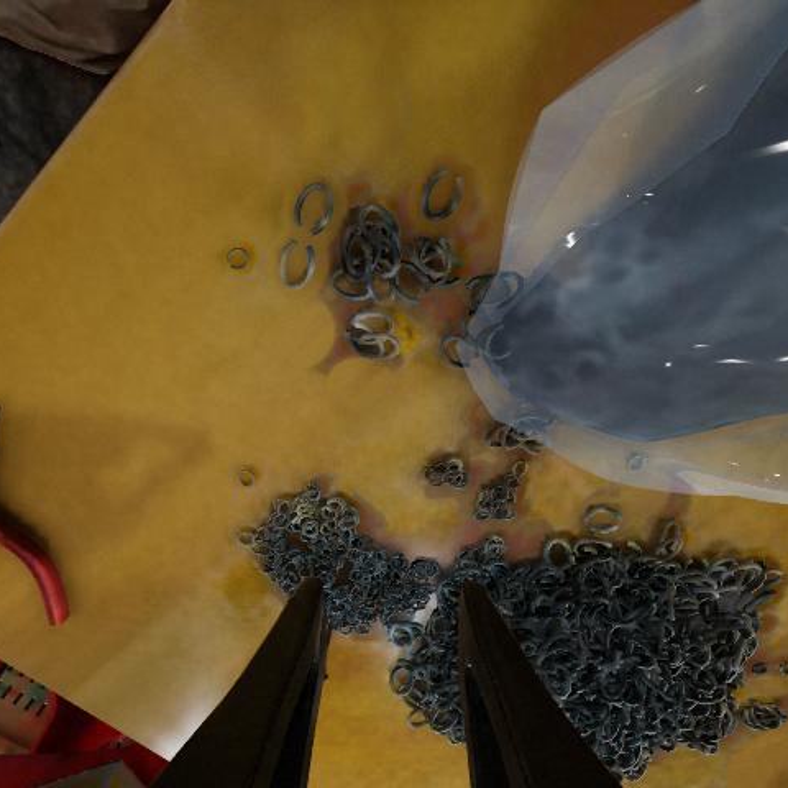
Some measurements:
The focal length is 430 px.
* **fingertips to the spot at pixel (86, 283) along approach axis:** 10.8cm
* **measured depth of the spot at pixel (210, 161):** 16.2cm
* **the spot at pixel (398, 117) distance (gripper tips):** 16.0cm
* **the spot at pixel (210, 161) lateral position vs fingertips:** 7.0cm to the left
